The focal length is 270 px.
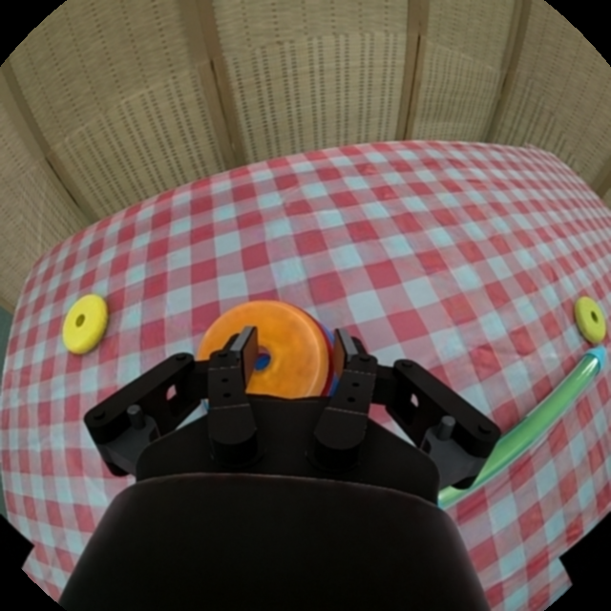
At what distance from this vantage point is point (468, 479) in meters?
0.064

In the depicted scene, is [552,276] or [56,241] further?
[56,241]

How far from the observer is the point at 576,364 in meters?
0.194

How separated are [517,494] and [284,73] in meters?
0.825

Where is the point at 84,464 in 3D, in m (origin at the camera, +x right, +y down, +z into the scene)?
(-0.223, 0.160, 0.169)

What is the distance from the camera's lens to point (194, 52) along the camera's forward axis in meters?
0.365

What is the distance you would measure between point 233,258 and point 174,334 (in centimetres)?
10.4

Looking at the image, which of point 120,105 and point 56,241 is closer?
point 120,105

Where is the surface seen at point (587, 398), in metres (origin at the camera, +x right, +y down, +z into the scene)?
(0.330, 0.109, 0.172)

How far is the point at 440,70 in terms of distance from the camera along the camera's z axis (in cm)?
48.7

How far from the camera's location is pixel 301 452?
63 millimetres

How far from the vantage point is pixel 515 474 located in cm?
15.4

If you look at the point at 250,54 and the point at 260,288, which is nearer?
the point at 260,288

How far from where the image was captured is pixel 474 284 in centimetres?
25.2

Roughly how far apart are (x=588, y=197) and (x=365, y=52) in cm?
68.3

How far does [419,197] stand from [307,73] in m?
0.458

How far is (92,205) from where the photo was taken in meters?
0.625
